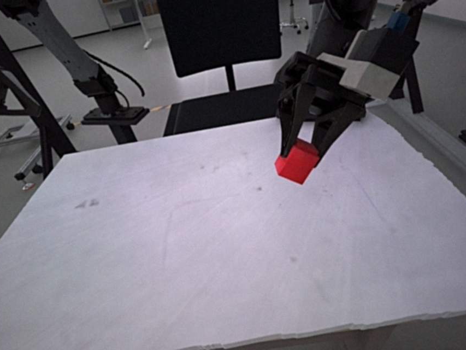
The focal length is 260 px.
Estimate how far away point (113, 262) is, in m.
0.411
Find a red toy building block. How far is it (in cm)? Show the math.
Location: (296, 167)
Edge pixels: (285, 178), (308, 142)
Size in pixels = sqrt((308 - 285)^2 + (178 - 142)^2) = 43 px
True size ≈ 4.9 cm
Distance = focal length * true size / size in pixels = 260 * 4.9 / 43 = 29.6 cm
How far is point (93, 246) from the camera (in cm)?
44.3
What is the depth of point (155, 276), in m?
0.379
